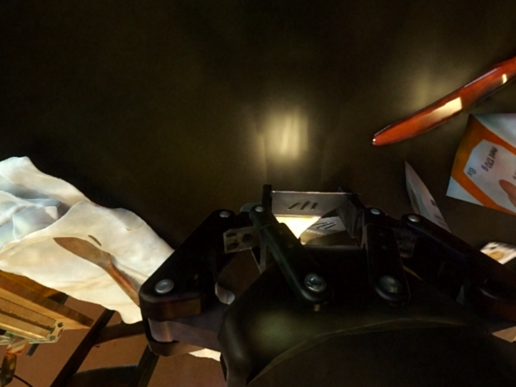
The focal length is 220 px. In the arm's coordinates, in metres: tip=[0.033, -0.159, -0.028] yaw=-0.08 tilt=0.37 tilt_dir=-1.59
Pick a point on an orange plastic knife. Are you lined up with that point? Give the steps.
Orange plastic knife: pixel (485, 81)
Going straight down, the gripper lands at: (297, 158)
Gap right in the image ≈ 0.125 m
Gap up in the image ≈ 0.077 m
Image right, in the arm's axes = (cos(yaw), sin(yaw)) = (cos(-0.08), sin(-0.08)) = (0.997, -0.080)
Image up, in the arm's axes = (-sin(yaw), cos(yaw)) = (0.080, 0.997)
Move = gap right × image right + gap up × image up = 0.125 × (0.997, -0.080) + 0.077 × (0.080, 0.997) = (0.131, 0.067) m
Target = tip + move = (0.033, -0.159) + (0.131, 0.067) = (0.164, -0.092) m
Distance to move = √(0.131² + 0.067²) = 0.147 m
Lined up (within 0.02 m)? 0.147 ≥ 0.02, so no
